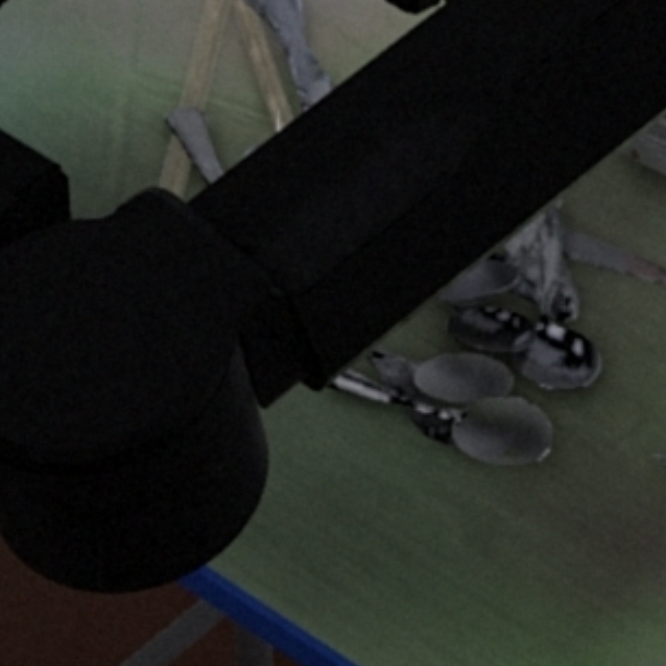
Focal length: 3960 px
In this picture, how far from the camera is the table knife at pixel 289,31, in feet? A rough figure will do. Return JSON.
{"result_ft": 8}
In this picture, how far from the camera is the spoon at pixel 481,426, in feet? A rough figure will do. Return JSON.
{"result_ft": 7}
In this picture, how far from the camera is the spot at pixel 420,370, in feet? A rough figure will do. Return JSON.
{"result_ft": 7}
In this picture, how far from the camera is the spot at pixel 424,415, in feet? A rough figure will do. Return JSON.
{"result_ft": 7}
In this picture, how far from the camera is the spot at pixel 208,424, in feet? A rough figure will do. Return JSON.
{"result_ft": 5}
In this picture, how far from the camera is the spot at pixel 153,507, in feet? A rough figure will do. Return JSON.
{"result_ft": 5}
